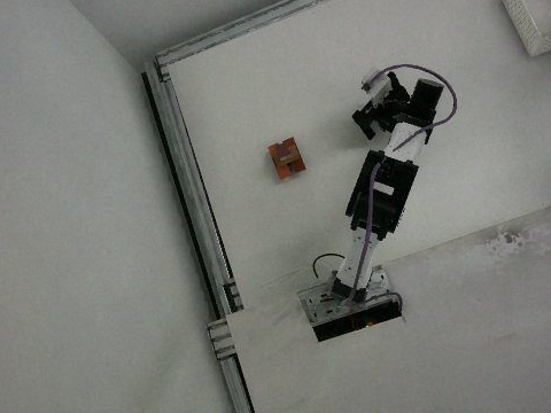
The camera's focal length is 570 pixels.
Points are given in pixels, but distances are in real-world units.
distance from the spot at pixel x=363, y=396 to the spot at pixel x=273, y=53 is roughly 0.89 m
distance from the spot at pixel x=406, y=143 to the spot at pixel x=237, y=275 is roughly 0.57 m
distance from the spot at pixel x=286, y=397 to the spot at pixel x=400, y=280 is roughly 0.39 m
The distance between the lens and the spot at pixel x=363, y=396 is 1.33 m.
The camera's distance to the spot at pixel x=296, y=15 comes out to 1.53 m.
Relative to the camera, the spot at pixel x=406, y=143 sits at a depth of 1.07 m.
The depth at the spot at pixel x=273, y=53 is 1.52 m.
